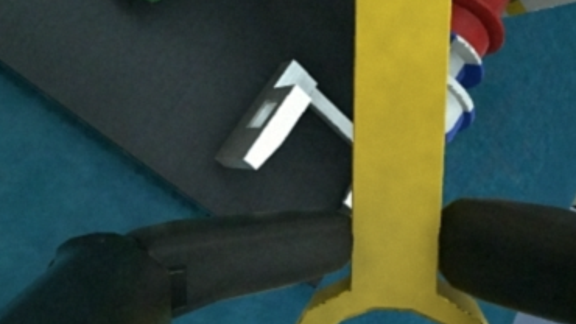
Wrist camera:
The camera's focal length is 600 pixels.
pixel (178, 162) depth value (cm)	23.8
pixel (495, 203)–the connecting rod @ (389, 173) distance (cm)	1.9
the connecting rod @ (389, 173) distance to camera (cm)	10.5
pixel (196, 122) camera depth (cm)	24.1
depth reading for pixel (438, 234) (cm)	10.5
pixel (558, 73) vs pixel (495, 203) farther	pixel (558, 73)
range to pixel (327, 243) (cm)	10.4
